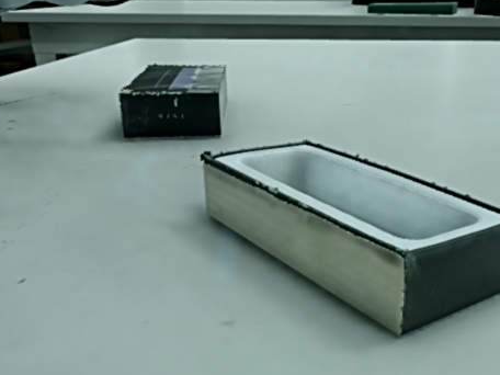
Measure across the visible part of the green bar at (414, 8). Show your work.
Physical span ≈ 14.4 cm
Edges: (367, 8), (457, 8)
Apparent span = 457 - 367 = 90 px
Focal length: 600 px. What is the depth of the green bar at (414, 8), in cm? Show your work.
Depth = focal length × physical span / apparent span = 600 × 14.4 / 90 = 96.0 cm
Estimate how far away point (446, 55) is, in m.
0.699
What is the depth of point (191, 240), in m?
0.208
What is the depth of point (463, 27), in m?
0.963
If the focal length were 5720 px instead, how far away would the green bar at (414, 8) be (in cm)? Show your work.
Depth = focal length × physical span / apparent span = 5720 × 14.4 / 90 = 915.2 cm
